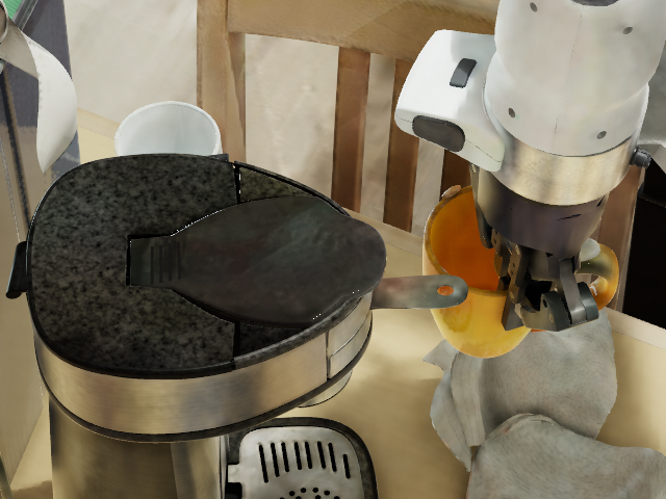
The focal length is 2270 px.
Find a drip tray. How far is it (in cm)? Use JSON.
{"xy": [287, 481], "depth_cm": 153.6}
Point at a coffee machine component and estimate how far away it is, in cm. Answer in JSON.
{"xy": [395, 294], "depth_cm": 130.8}
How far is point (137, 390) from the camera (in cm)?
124.3
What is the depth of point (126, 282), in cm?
127.7
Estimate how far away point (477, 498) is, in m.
1.536
